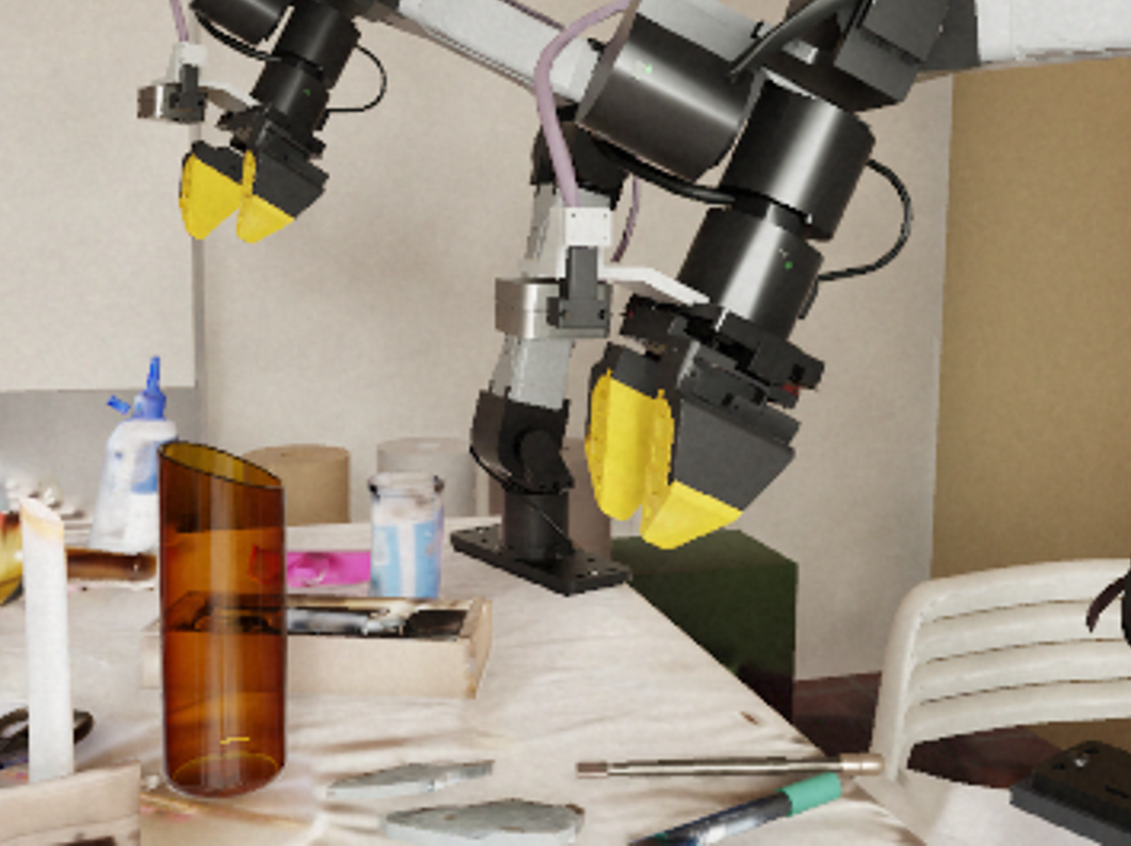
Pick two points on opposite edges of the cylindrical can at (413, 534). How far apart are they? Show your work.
True size ≈ 5.7 cm
Edges: (370, 534), (444, 534)
Size in the image = 444 − 370 = 74 px
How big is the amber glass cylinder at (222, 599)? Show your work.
True size ≈ 19.0 cm
Edges: (222, 450), (222, 798)
Size in the image = 798 − 450 = 348 px
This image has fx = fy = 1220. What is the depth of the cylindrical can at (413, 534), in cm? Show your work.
Distance from the camera = focal length × true size ÷ size in the image = 1220 × 5.7 ÷ 74 = 94.0 cm
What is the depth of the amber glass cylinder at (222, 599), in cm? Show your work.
Distance from the camera = focal length × true size ÷ size in the image = 1220 × 19.0 ÷ 348 = 66.6 cm
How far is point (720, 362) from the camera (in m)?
0.495
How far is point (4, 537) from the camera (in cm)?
99.6
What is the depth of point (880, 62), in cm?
50.8
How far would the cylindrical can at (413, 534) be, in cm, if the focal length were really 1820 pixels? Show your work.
Distance from the camera = focal length × true size ÷ size in the image = 1820 × 5.7 ÷ 74 = 140.2 cm
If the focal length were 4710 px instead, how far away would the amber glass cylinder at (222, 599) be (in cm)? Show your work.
Distance from the camera = focal length × true size ÷ size in the image = 4710 × 19.0 ÷ 348 = 257.2 cm
